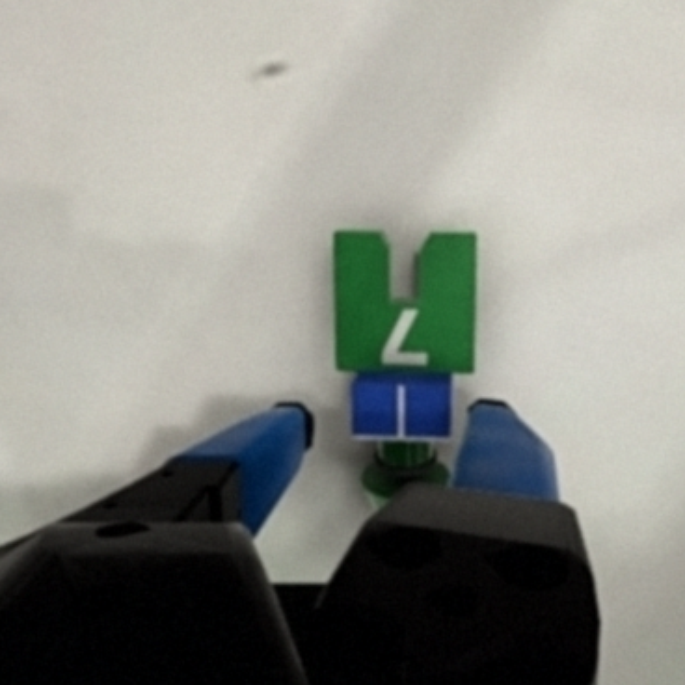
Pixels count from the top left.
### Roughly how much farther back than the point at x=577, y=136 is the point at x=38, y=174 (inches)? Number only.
1.1

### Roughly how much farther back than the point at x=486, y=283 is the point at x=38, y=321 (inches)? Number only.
1.0

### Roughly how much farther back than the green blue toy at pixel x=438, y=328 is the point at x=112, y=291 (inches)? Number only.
1.1

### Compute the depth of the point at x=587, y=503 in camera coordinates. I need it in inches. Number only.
6.4

